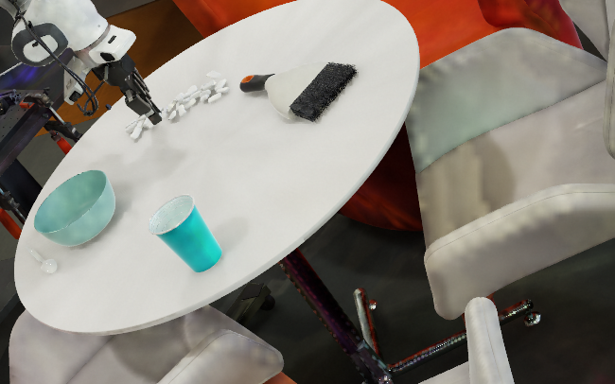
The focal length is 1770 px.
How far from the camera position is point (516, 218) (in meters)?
2.972

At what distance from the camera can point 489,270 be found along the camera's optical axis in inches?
120.96

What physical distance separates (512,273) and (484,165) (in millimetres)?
330

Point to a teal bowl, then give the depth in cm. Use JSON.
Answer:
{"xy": [89, 214], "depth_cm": 332.5}

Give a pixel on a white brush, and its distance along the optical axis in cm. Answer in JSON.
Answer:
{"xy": [305, 89], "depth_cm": 330.4}

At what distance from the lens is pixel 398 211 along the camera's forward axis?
13.279 feet

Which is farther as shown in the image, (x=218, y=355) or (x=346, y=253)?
(x=346, y=253)

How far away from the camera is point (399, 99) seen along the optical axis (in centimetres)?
315.2

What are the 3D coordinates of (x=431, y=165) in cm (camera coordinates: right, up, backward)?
(24.6, 5.3, -349.4)

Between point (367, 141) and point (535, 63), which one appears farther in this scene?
point (535, 63)

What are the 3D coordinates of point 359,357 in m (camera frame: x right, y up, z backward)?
(0.107, -0.344, -3.673)

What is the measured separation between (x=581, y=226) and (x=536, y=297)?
2.494ft

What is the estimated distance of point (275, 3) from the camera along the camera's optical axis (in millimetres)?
4206

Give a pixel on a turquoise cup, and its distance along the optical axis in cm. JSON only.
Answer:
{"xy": [166, 224], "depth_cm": 308.7}

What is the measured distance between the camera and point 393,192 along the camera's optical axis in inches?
157.25

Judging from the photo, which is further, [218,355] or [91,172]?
[91,172]

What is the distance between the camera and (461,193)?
131.87 inches

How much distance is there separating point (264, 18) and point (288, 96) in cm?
41.7

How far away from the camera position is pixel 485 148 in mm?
3417

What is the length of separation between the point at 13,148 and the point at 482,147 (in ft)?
3.229
